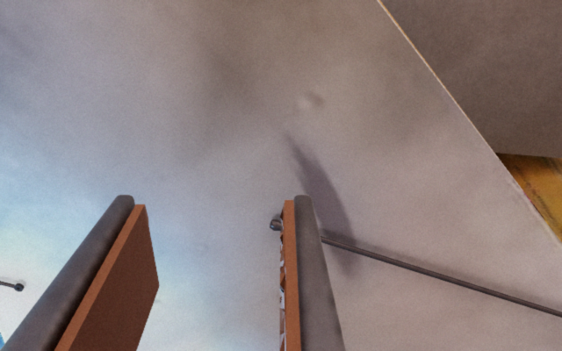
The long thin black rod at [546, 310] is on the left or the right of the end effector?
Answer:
right
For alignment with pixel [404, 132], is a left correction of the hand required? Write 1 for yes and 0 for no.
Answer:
0
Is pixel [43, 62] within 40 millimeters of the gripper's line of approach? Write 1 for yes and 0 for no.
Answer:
0
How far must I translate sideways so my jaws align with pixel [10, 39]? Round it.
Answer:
left 6 centimeters
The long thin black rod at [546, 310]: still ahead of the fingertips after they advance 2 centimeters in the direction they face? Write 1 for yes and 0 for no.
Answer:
1
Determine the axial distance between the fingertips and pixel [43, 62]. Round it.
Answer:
about 3 centimeters
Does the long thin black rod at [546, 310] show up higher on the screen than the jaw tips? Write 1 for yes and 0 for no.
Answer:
0
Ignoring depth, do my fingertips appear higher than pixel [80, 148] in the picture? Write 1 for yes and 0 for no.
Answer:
0
